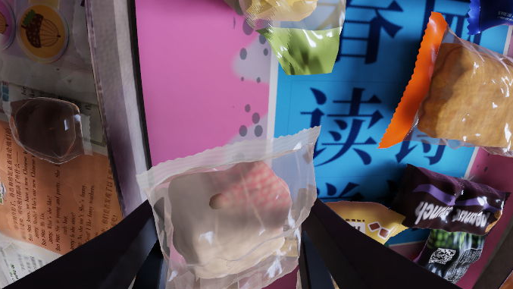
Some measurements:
Question: Compute the distance along the gripper's forward axis from the finger tips to the dark purple snack bar near column 477, row 205. Answer in meters. Answer in JSON.
Answer: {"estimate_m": 0.019}

Question: For the fingers to point straight at the cracker packet near column 461, row 92, how much horizontal and vertical travel is needed? Answer in meters. Answer in JSON. Count right and up as positive.
Answer: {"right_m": 0.087, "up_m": 0.034}

Question: Along the line the hand is pointing, how far ahead of the fingertips does the cracker packet near column 461, row 92 lie? Answer in meters. Answer in JSON.
Answer: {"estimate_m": 0.016}

